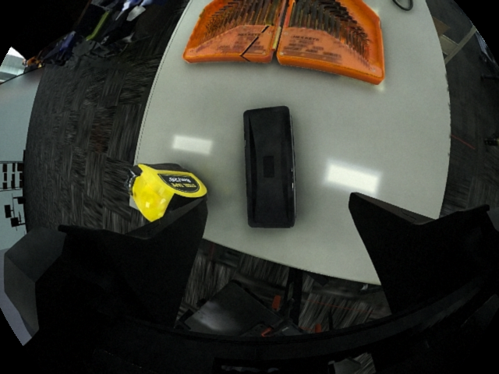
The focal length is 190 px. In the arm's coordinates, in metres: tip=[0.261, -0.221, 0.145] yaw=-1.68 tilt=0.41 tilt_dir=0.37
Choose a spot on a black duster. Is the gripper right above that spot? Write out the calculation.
Black duster: pixel (271, 167)
Spot straight below the gripper: (288, 193)
Offset right in the image: about -0.015 m
Offset up in the image: about 0.027 m
Image right, in the arm's axes = (cos(yaw), sin(yaw)) = (cos(-1.68), sin(-1.68)) = (-0.109, -0.994)
Image up, in the arm's axes = (-sin(yaw), cos(yaw)) = (0.994, -0.109)
Move = offset right * image right + offset up * image up = -0.015 * (-0.109, -0.994) + 0.027 * (0.994, -0.109) = (0.028, 0.012) m
Goal = tip + move = (0.261, -0.221) + (0.028, 0.012) = (0.289, -0.209) m
Distance to move = sqrt(0.028^2 + 0.012^2) = 0.030 m
Lined up (within 0.02 m)? 0.030 >= 0.02, so no
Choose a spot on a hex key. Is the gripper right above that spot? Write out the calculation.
Hex key: pixel (295, 22)
Spot straight below the gripper: (288, 193)
Offset right in the image: about 0.030 m
Offset up in the image: about 0.220 m
Image right, in the arm's axes = (cos(yaw), sin(yaw)) = (cos(-1.68), sin(-1.68)) = (-0.109, -0.994)
Image up, in the arm's axes = (-sin(yaw), cos(yaw)) = (0.994, -0.109)
Move = offset right * image right + offset up * image up = 0.030 * (-0.109, -0.994) + 0.220 * (0.994, -0.109) = (0.215, -0.054) m
Goal = tip + move = (0.261, -0.221) + (0.215, -0.054) = (0.476, -0.275) m
Distance to move = sqrt(0.215^2 + (-0.054)^2) = 0.222 m
Lined up (within 0.02 m)? 0.222 >= 0.02, so no
